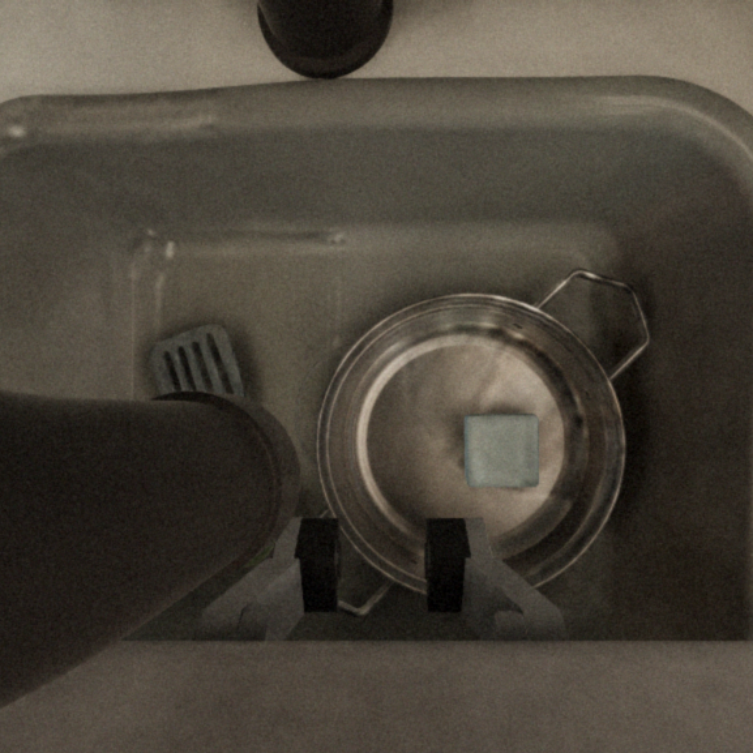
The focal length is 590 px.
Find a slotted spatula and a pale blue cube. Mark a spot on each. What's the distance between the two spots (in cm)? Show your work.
Slotted spatula: at (227, 356), depth ≈ 22.3 cm
Pale blue cube: at (514, 449), depth ≈ 19.4 cm
Difference across the image ≈ 10.8 cm
Depth difference = 22.3 − 19.4 = 2.9 cm
Total distance = √(difference across the image² + depth difference²) = √(10.8² + 2.9²) = 11.2 cm
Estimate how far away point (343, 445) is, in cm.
21.9
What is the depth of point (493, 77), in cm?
15.2
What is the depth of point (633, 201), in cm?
18.5
